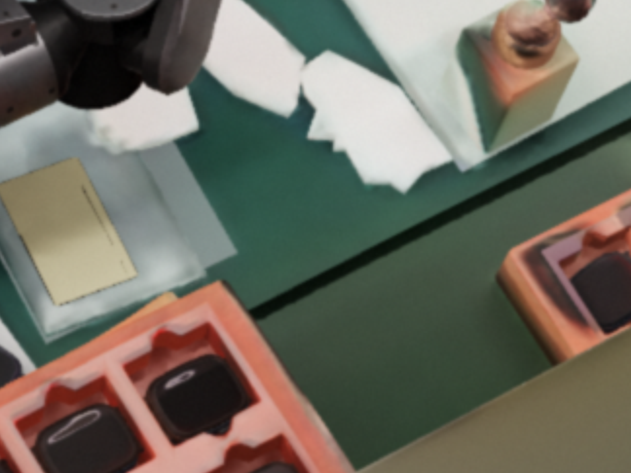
The grey translucent plastic sheet @ (168, 252) appears at a camera distance of 7ft.
The real-world distance between pixel (540, 269) and pixel (121, 378) is approximately 1ft.
From the viewpoint of this photo, pixel (121, 378) is 6ft away.
